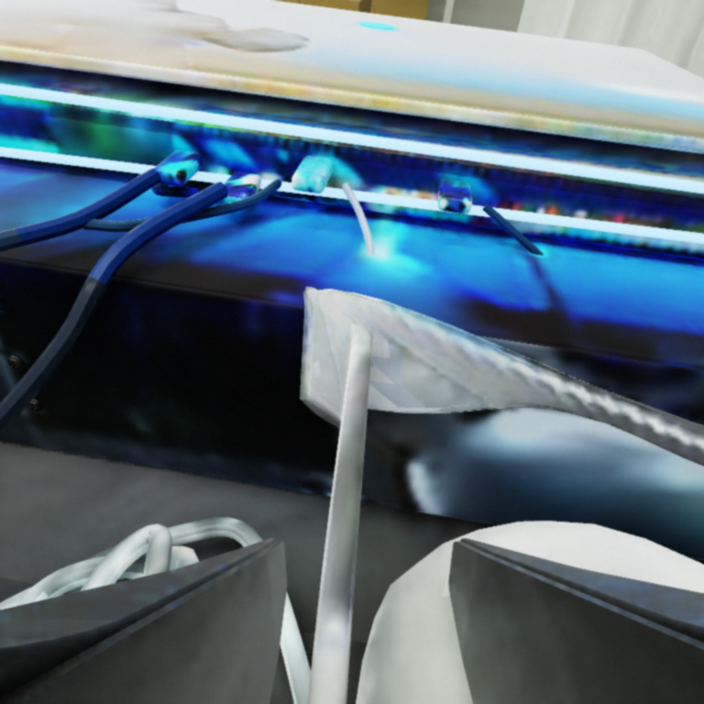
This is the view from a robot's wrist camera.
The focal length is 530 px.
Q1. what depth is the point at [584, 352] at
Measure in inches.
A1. 6 inches

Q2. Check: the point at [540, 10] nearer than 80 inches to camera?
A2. yes

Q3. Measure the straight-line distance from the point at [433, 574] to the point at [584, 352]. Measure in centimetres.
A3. 9 centimetres

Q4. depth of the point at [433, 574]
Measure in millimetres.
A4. 116 millimetres

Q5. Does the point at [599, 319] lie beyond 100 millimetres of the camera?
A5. yes

